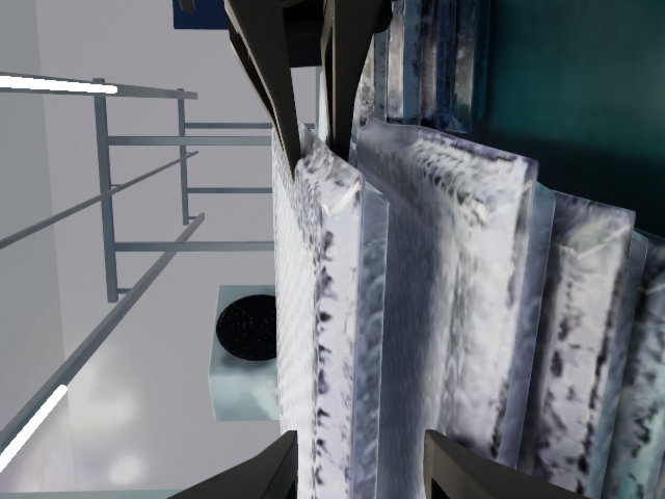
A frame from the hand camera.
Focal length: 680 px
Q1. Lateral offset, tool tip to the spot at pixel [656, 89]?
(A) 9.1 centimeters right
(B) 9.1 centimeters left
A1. A

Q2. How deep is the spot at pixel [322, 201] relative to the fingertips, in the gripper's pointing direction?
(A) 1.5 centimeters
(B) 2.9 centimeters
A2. B

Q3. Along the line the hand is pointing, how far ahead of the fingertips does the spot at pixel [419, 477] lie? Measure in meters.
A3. 0.021 meters.

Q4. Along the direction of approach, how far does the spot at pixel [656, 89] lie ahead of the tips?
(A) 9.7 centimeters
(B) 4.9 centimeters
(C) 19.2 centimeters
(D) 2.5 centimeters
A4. B

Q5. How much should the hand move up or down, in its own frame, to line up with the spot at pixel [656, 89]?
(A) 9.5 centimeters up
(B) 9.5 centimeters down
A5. A

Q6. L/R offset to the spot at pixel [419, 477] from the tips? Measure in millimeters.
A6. 20 millimeters right.

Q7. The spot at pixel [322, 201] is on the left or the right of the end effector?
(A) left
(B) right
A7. A

